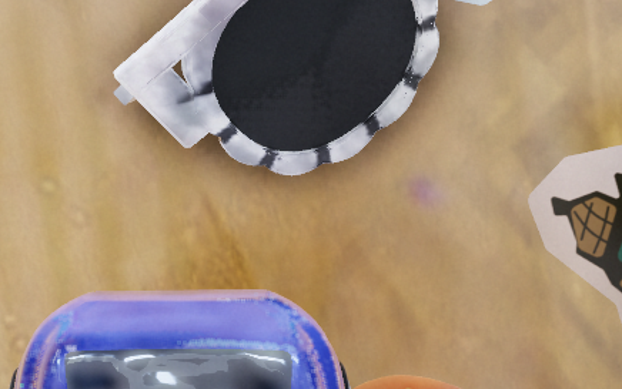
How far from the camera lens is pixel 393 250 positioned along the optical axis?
8.15 inches

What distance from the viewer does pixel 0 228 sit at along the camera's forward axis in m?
0.202

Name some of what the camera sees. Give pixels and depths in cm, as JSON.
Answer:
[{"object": "sunglasses", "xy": [246, 46], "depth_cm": 18.6}]

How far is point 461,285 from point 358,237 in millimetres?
22

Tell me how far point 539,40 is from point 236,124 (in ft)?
0.198

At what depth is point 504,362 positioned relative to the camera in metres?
0.209

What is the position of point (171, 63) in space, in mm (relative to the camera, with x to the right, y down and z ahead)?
(-24, -22, 184)

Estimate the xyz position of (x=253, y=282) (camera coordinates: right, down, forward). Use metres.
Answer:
(-0.011, 0.017, 0.205)

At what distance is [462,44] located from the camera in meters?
0.207

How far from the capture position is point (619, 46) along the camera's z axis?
0.209m

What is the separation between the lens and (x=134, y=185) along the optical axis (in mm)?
203

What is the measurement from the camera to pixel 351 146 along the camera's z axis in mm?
201

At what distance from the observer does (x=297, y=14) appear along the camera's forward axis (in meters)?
0.186
